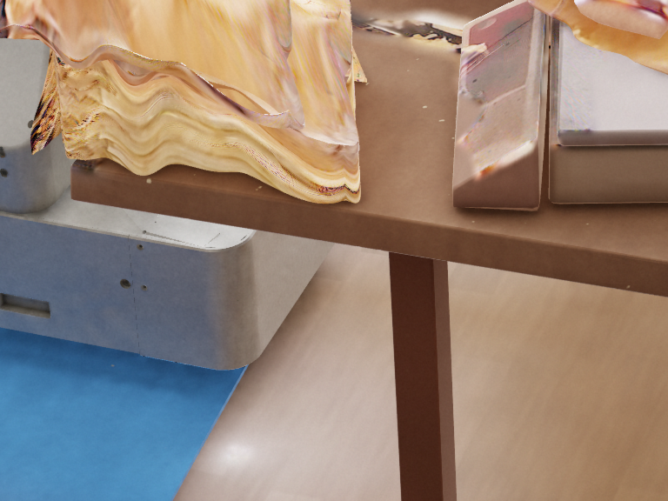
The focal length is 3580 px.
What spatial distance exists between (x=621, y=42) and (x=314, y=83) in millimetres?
318

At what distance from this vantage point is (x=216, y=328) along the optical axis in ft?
15.108

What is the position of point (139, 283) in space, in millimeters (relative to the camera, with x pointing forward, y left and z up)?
(4609, 251, -42)

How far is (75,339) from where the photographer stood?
15.435ft

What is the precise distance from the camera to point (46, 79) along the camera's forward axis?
12.199 feet

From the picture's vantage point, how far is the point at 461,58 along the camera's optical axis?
3801mm

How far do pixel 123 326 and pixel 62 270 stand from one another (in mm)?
109

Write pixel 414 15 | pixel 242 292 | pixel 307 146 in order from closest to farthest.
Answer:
pixel 307 146 → pixel 414 15 → pixel 242 292

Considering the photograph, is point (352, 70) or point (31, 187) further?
point (31, 187)

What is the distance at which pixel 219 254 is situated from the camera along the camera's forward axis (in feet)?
14.894

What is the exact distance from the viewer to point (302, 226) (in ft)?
11.968

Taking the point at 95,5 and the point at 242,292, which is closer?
the point at 95,5

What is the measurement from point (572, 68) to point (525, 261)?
0.215 m

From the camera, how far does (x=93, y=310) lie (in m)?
4.665

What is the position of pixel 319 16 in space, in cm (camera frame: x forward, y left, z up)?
(373.8, 1.5, 24.5)

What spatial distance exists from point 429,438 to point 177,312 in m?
0.769

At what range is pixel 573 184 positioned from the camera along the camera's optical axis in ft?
11.773
